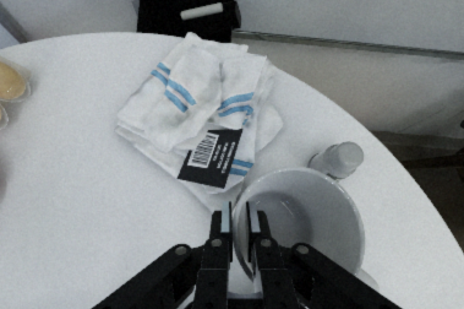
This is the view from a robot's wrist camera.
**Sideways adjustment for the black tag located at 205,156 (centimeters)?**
left by 3.4 centimeters

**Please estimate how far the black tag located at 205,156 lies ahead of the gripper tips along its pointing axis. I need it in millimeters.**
100 millimeters

